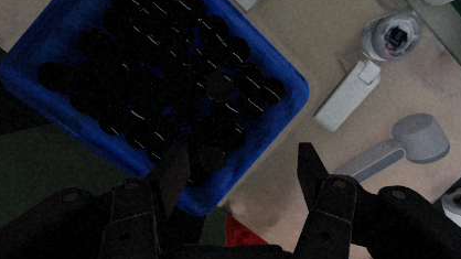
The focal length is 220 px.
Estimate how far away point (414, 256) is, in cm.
7.6
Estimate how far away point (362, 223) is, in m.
0.078
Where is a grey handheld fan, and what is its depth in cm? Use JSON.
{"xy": [411, 131], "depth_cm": 30.4}
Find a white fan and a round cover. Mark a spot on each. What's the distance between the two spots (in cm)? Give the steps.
White fan: at (398, 42), depth ≈ 27.8 cm
Round cover: at (217, 83), depth ≈ 28.3 cm
Gap across the image ≈ 23.2 cm
Depth gap = 28.3 - 27.8 = 0.5 cm
Total distance = √(gap across the image² + depth gap²) = √(23.2² + 0.5²) = 23.2 cm
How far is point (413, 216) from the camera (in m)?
0.067
